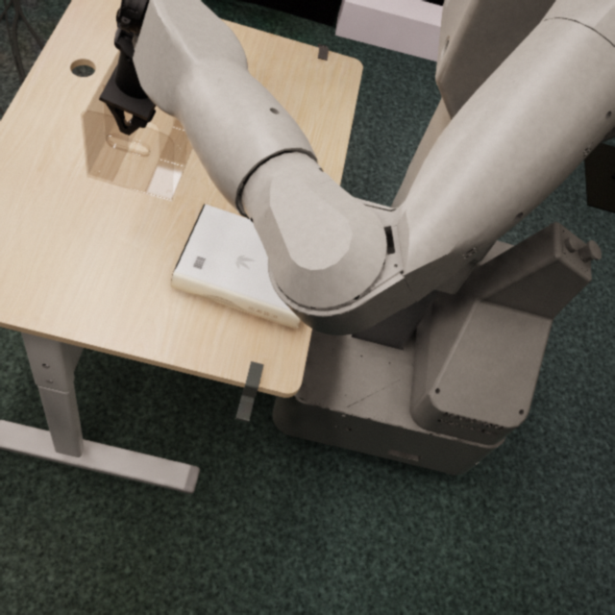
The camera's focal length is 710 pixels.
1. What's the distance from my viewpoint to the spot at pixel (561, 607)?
1.64 m
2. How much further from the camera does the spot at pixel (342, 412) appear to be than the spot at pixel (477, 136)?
0.90 m
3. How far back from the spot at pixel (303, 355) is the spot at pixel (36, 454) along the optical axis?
0.44 m
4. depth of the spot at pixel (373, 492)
1.69 m
